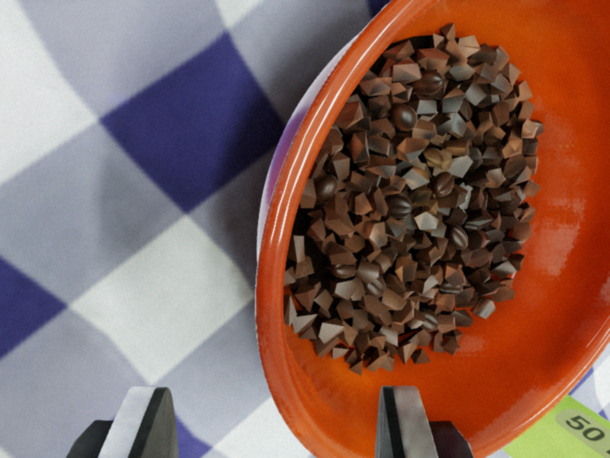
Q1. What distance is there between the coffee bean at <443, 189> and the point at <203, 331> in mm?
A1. 93

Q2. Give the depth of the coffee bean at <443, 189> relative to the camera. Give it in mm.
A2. 187

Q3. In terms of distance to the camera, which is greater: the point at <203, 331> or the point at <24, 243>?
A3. point at <203, 331>

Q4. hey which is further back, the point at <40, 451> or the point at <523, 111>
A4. point at <523, 111>

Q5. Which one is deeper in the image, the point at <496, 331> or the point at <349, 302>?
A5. point at <496, 331>

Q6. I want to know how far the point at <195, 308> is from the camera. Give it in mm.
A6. 184

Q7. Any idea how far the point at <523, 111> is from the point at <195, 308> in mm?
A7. 136

